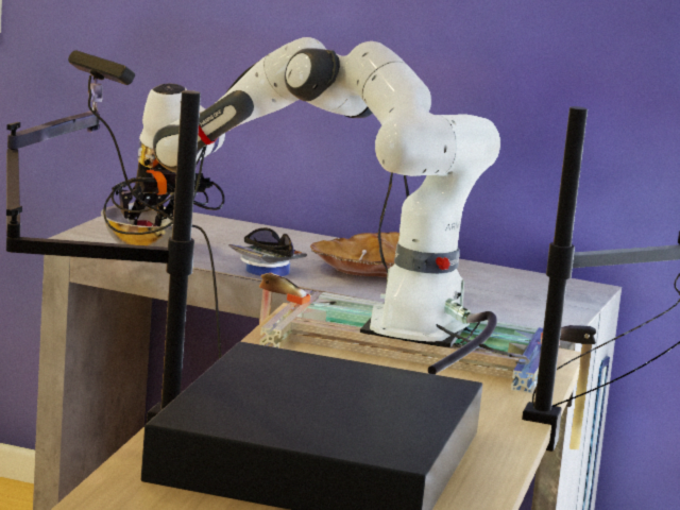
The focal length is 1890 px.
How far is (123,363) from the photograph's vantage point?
4.493 metres

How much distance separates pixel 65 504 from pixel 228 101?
1328mm

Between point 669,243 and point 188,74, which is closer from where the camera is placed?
point 669,243

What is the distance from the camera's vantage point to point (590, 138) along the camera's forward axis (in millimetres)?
4164

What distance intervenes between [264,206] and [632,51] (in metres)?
0.947

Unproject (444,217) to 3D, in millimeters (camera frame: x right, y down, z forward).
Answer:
(193, -70, 3475)

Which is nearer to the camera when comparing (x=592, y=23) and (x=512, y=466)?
(x=512, y=466)

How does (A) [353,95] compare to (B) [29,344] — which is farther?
(B) [29,344]

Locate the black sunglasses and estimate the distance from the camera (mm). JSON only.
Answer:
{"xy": [257, 237], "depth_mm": 4079}

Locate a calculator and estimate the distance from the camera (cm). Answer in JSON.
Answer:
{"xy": [268, 256], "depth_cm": 396.1}

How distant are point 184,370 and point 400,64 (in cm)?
131.0

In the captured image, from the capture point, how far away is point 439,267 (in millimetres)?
3478

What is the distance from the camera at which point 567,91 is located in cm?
415.6

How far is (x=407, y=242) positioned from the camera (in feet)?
11.487

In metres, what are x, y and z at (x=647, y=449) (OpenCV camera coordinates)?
(0.699, 0.443, 4.282)

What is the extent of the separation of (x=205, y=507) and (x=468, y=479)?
0.439 m

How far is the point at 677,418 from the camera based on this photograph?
4244mm

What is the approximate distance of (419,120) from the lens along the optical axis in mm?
3431

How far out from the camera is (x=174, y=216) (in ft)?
9.687
